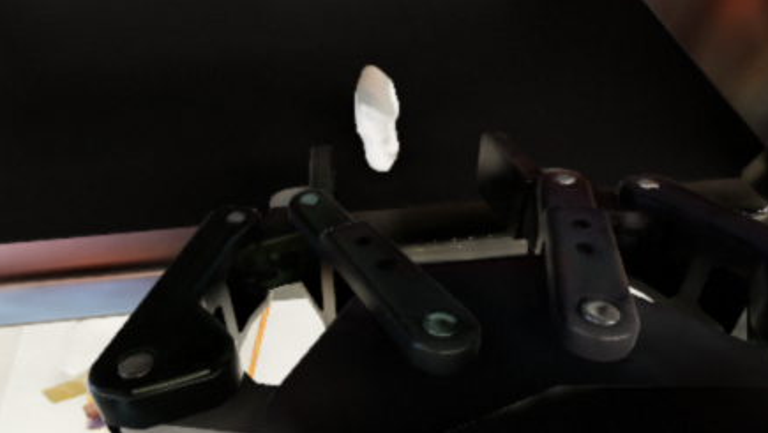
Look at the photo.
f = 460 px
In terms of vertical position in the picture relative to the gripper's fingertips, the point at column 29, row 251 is further down.
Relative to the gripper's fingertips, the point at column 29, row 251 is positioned 0.167 metres to the left, 0.055 metres down and 0.031 metres forward.
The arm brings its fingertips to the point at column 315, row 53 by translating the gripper 0.030 metres to the left, 0.008 metres up and 0.153 metres forward.
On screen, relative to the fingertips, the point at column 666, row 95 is higher.
